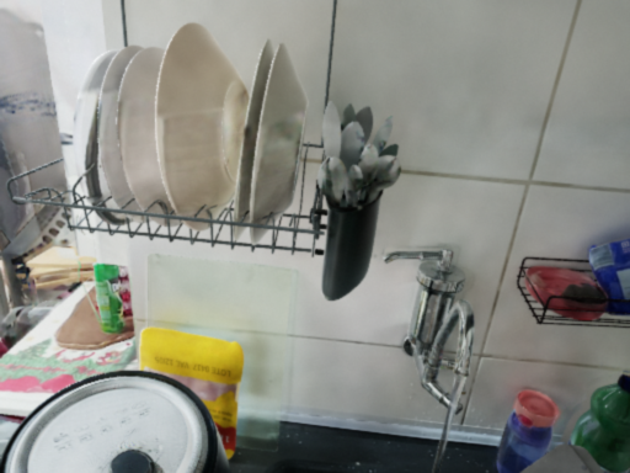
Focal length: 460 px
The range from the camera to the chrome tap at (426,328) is 0.749 meters.
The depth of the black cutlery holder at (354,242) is 0.514 meters.
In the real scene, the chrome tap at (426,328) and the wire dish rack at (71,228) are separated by 0.542 meters, point to point.
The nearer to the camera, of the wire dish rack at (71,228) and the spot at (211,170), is the spot at (211,170).
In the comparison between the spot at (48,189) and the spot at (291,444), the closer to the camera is the spot at (48,189).
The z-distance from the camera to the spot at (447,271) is 0.727 meters.
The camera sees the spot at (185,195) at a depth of 0.484 meters.
